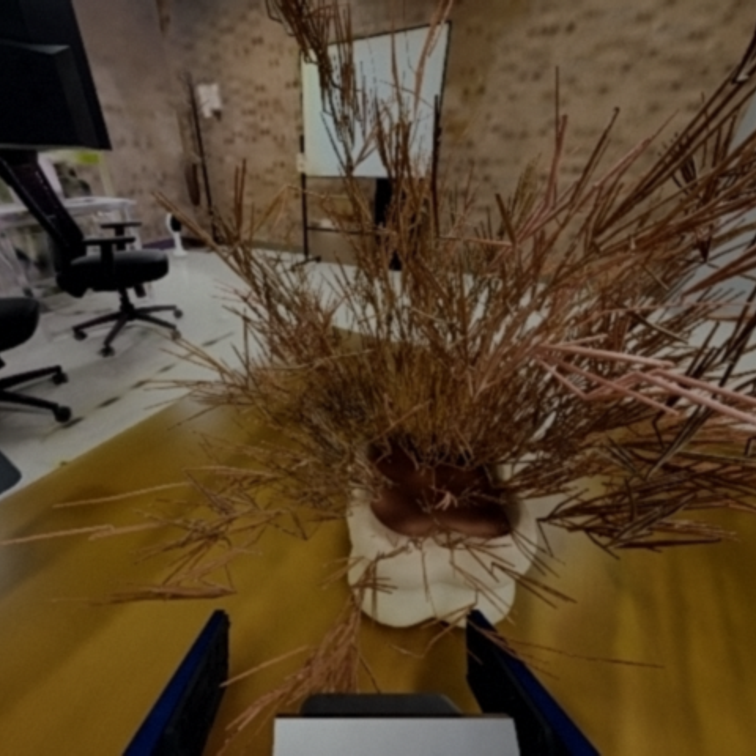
Prompt: For the next grasp on point 87,570, shift left or shift right?
Response: left

Prompt: Which way and how far, horizontally and vertically, to line the fingers up with point 118,730 (meters)?
Response: left 0.108 m and down 0.065 m

Prompt: Point 227,583 is how far from the camera (meters)?
Response: about 0.234 m

Prompt: How much reach is still needed along the approach axis to get level with point 118,730 (meters)?
Response: about 0.044 m

Prompt: Should the hand be moved left or right to match up with point 227,583?
Response: left

